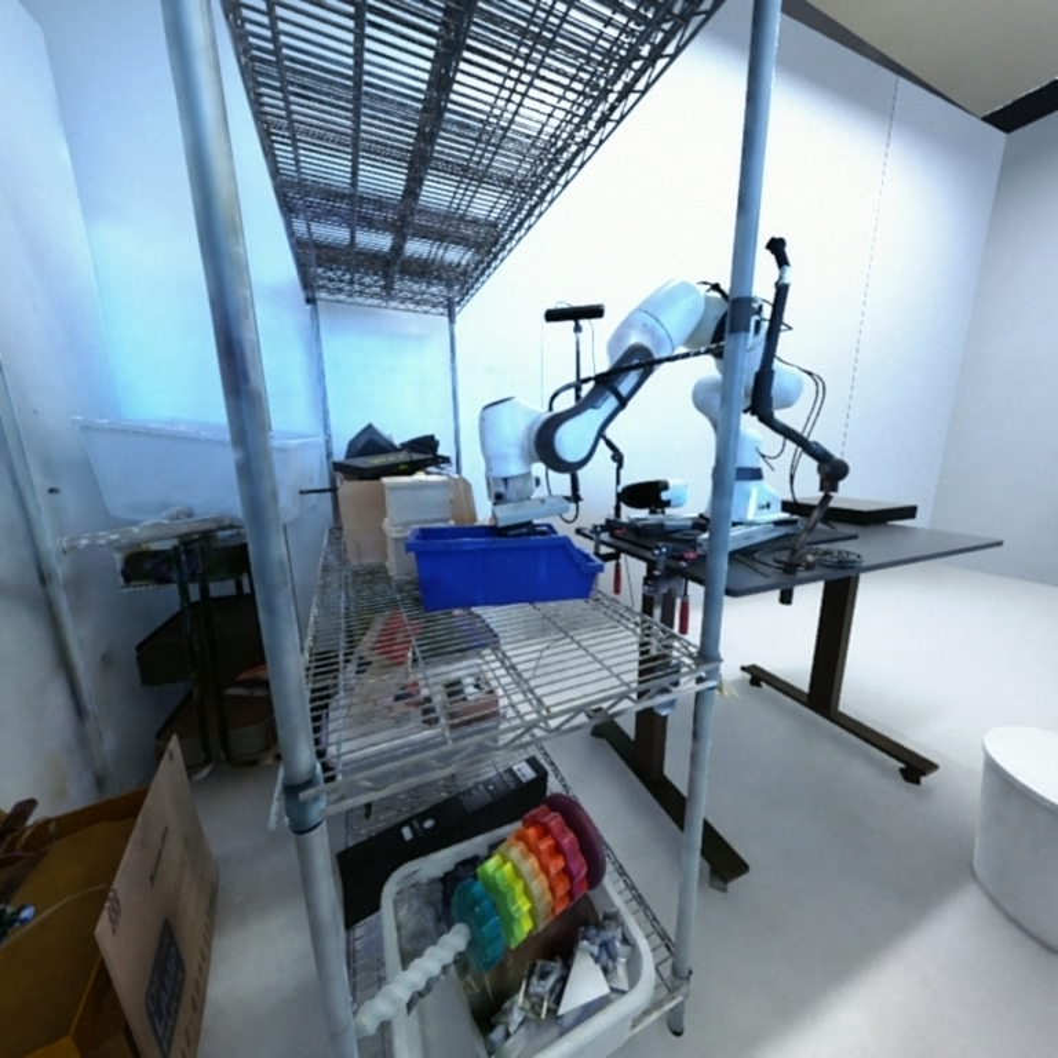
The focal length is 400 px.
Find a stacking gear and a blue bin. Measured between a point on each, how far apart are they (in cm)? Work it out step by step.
Stacking gear: at (463, 898), depth: about 57.6 cm
Blue bin: at (518, 571), depth: about 73.3 cm
Gap in the image plane: about 46.4 cm
Depth gap = 73.3 - 57.6 = 15.7 cm
Distance = sqrt(gap in the image plane^2 + depth gap^2) = sqrt(46.4^2 + 15.7^2) = 49.0 cm
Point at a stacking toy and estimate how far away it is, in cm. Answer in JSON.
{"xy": [458, 938], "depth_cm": 55.6}
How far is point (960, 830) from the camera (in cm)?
105.1
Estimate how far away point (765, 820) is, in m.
1.08
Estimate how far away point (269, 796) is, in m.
1.18
